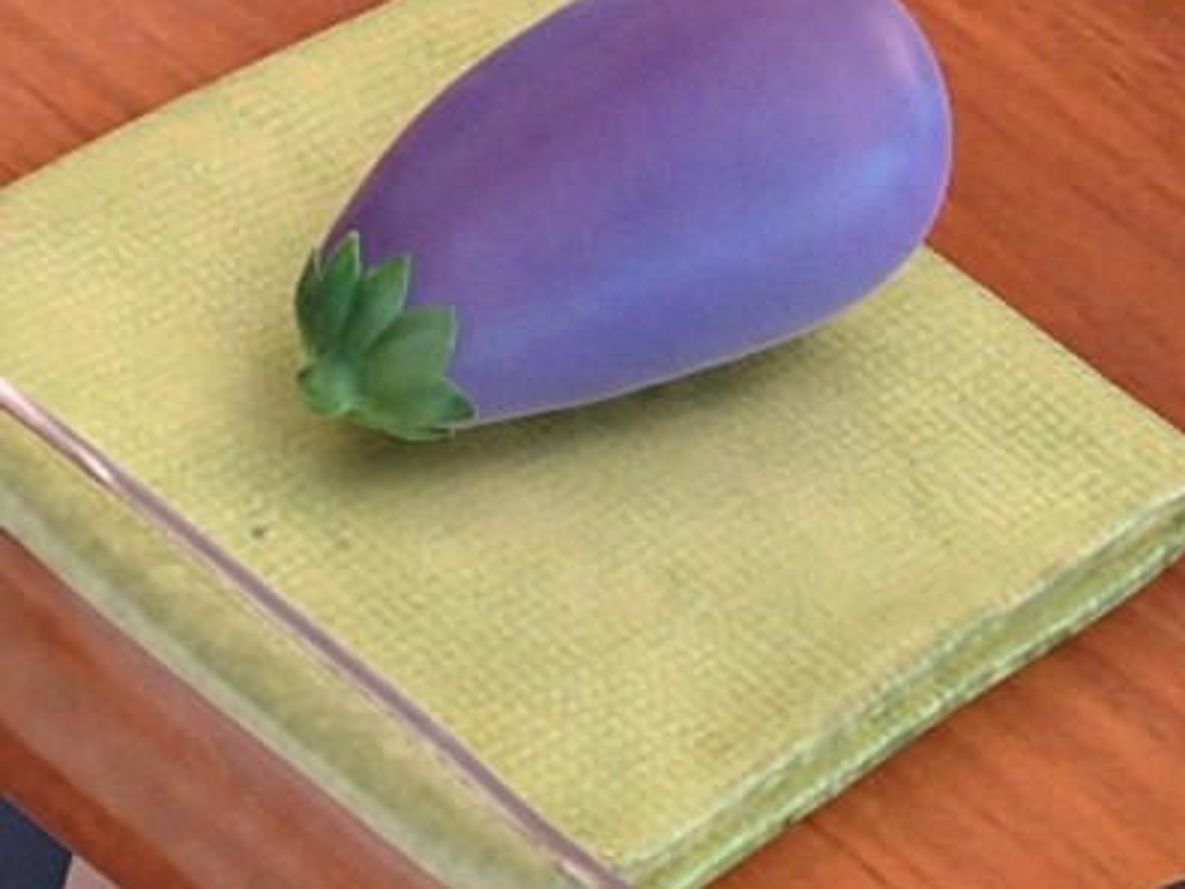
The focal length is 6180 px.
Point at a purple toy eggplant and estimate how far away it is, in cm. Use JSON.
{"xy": [420, 312], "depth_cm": 58.7}
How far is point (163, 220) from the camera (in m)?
0.620
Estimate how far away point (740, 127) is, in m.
0.600
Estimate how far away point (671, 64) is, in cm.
60.1
